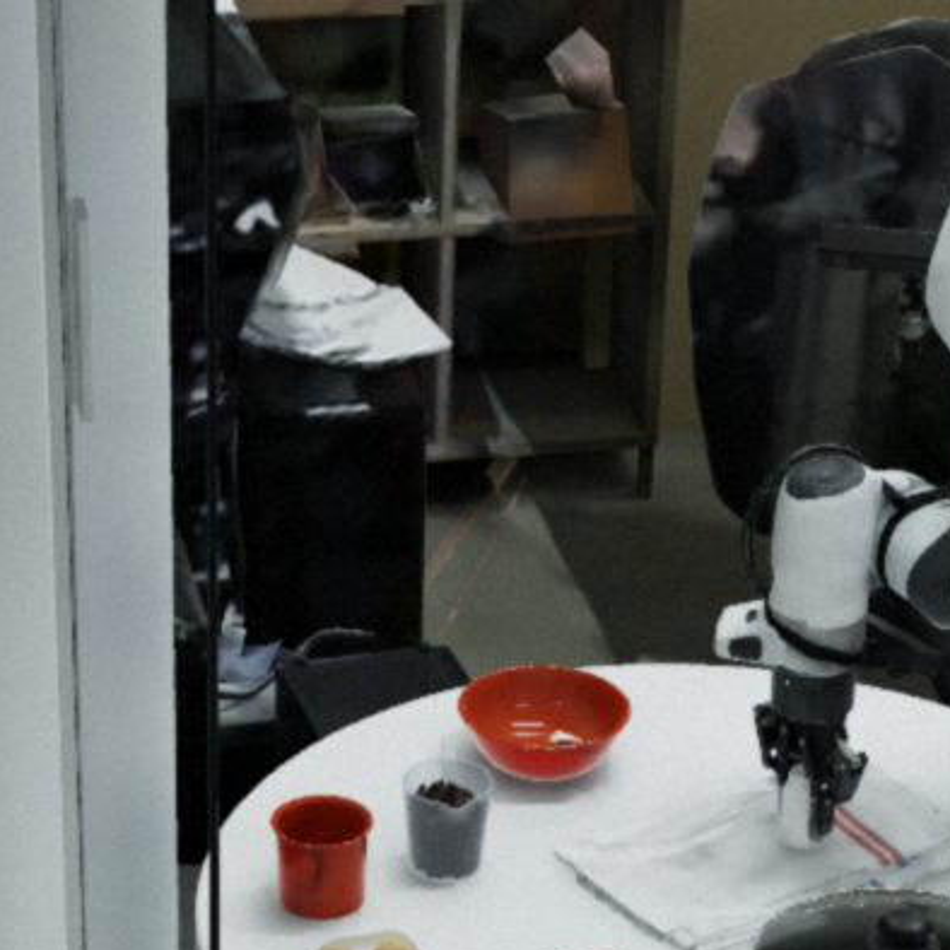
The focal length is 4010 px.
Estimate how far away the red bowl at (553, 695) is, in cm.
371.1
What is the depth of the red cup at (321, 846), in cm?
365.7
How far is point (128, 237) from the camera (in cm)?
177.8
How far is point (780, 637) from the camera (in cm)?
349.1
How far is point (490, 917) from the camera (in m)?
3.524
